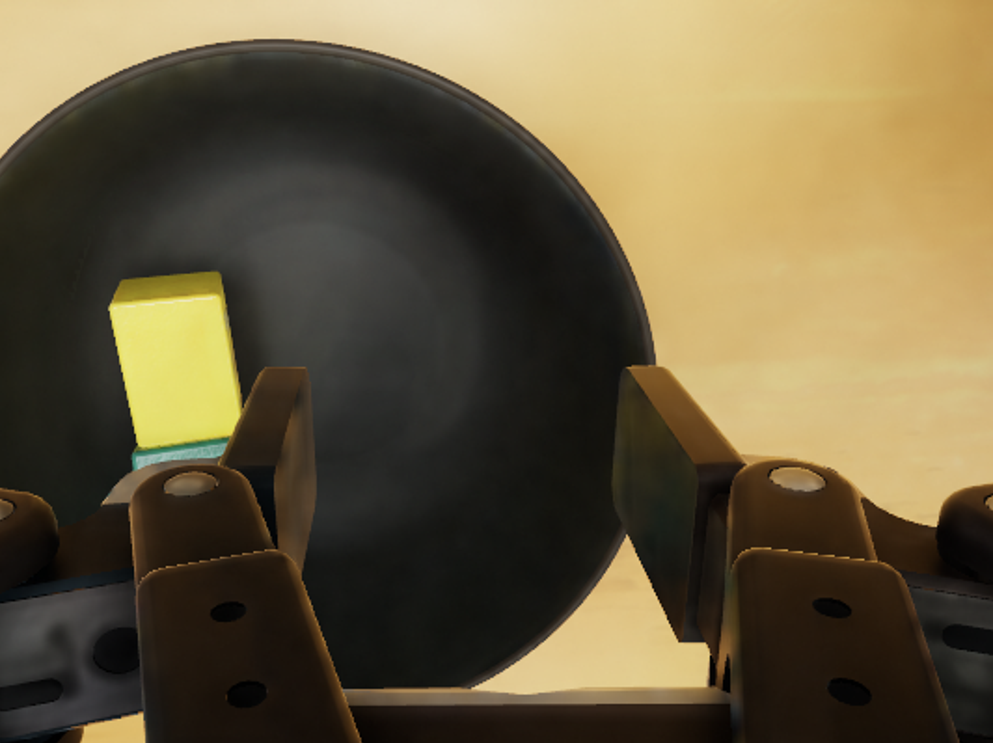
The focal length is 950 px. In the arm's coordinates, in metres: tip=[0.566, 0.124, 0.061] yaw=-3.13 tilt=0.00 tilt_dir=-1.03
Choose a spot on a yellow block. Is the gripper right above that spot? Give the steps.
Yellow block: pixel (159, 330)
Where the gripper would land: (443, 244)
Offset right in the picture ≈ -0.073 m
Offset up in the picture ≈ -0.016 m
Picture right, in the arm's axes = (cos(yaw), sin(yaw)) = (cos(-3.13), sin(-3.13)) = (-1.000, -0.012)
Picture up, in the arm's axes = (-sin(yaw), cos(yaw)) = (0.012, -1.000)
Move = offset right * picture right + offset up * picture up = -0.073 * (-1.000, -0.012) + (-0.016) * (0.012, -1.000) = (0.073, 0.017) m
Goal = tip + move = (0.566, 0.124) + (0.073, 0.017) = (0.639, 0.141) m
Distance to move = sqrt(0.073^2 + 0.017^2) = 0.075 m
Lined up (within 0.02 m)? 0.075 >= 0.02, so no
